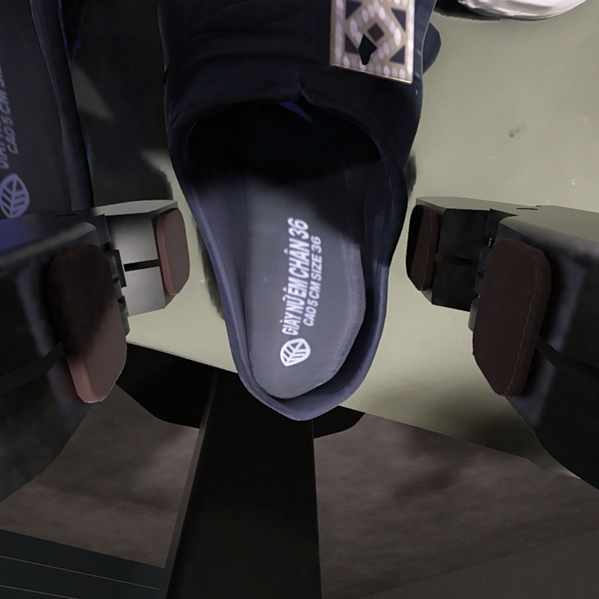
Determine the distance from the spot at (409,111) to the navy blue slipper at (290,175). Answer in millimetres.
52
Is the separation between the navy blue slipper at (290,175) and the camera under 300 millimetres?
yes
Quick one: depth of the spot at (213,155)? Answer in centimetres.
13.1
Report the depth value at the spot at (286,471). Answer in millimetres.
385
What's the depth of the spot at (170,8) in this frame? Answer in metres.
0.099
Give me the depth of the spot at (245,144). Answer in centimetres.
13.9
